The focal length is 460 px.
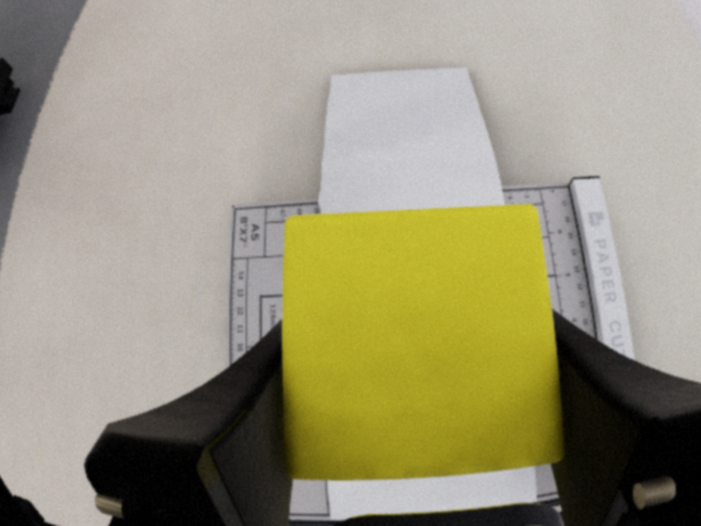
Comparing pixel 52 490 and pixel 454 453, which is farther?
pixel 52 490

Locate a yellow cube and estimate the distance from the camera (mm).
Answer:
(449, 322), 97 mm

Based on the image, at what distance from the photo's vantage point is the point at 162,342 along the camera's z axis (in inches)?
11.55

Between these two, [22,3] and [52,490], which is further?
[22,3]

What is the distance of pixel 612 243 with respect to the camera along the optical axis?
227mm

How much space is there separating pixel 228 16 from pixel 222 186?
176 millimetres

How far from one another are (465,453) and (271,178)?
0.261m

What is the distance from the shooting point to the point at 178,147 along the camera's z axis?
1.095 ft

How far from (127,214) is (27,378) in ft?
0.516

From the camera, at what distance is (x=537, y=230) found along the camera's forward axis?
0.100 m

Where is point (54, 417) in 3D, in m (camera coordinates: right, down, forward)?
(-0.225, 0.119, 0.287)

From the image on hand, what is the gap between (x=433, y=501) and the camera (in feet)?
0.694

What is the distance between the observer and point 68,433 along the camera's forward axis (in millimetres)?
283

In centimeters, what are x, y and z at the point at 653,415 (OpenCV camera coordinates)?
(4.4, 2.4, 5.6)

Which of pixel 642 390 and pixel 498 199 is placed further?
pixel 498 199

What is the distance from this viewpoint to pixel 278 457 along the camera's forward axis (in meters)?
0.096

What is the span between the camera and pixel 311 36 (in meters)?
0.350

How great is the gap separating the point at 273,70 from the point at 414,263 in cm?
29.8
